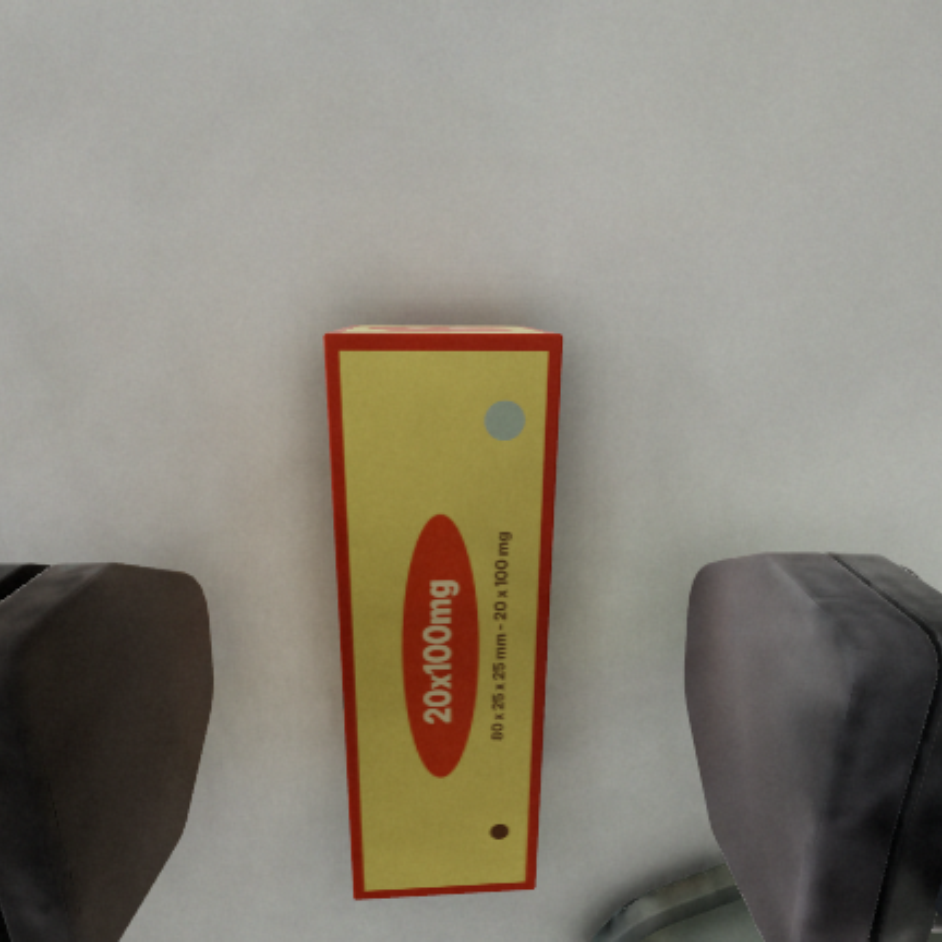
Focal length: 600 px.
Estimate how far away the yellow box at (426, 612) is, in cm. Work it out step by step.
Physical size ≈ 2.7 cm
Endpoints: (337, 612), (549, 612)
Apparent size = 549 − 337 = 212 px
Depth = focal length × physical size ÷ apparent size = 600 × 2.7 ÷ 212 = 7.6 cm
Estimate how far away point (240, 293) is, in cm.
8.9
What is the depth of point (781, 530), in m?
0.105
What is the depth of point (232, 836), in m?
0.115
